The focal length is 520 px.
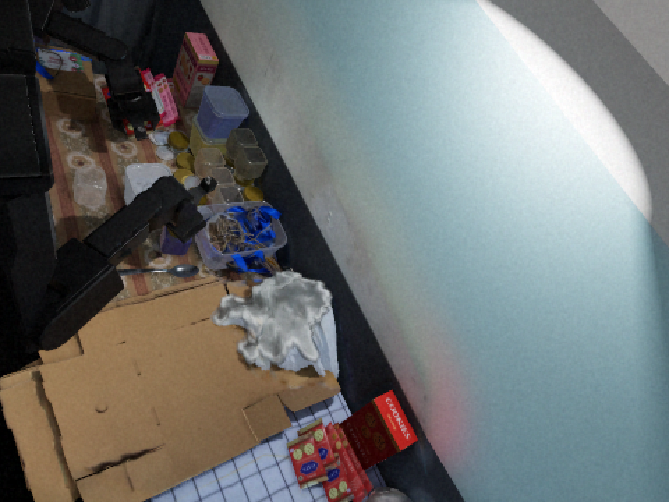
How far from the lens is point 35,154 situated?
636 mm

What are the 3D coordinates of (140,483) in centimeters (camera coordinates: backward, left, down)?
(-100.2, 35.9, 43.1)

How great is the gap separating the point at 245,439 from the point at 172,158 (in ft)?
2.606

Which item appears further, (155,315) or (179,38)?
(179,38)

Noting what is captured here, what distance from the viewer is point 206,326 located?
4.078 feet

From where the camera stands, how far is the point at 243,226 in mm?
1407

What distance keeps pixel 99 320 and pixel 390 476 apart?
734mm

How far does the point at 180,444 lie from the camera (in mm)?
1075

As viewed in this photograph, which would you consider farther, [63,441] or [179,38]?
[179,38]

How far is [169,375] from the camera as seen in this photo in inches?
45.00

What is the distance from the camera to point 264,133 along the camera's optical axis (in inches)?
55.33

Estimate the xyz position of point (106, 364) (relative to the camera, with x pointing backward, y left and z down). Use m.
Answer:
(-1.100, 0.460, 0.230)

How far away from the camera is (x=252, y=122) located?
1.440 meters

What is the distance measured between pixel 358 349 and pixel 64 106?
3.134 ft

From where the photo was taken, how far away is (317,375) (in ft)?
4.237

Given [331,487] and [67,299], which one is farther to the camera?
[331,487]

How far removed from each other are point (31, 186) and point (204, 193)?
0.490 meters
